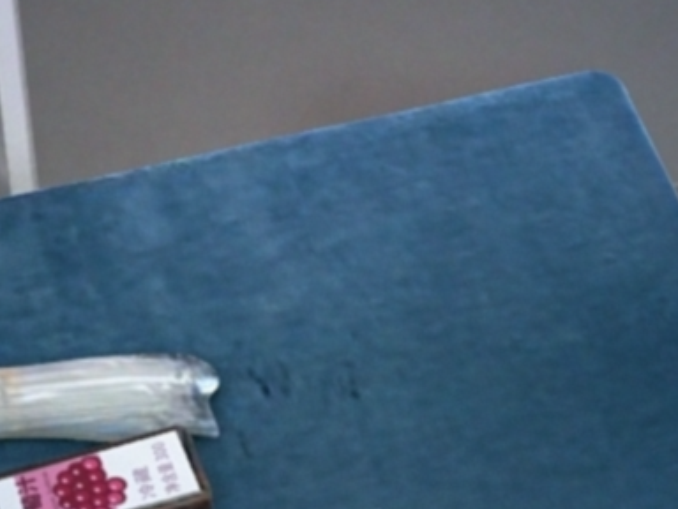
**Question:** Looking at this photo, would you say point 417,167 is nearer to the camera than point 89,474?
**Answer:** no

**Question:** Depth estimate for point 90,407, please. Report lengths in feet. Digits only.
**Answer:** 4.6

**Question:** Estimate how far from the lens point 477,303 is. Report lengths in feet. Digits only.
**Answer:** 4.9

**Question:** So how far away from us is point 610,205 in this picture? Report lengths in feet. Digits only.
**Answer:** 5.0

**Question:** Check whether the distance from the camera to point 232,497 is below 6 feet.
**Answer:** yes

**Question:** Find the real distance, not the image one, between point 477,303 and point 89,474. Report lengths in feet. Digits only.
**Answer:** 0.9

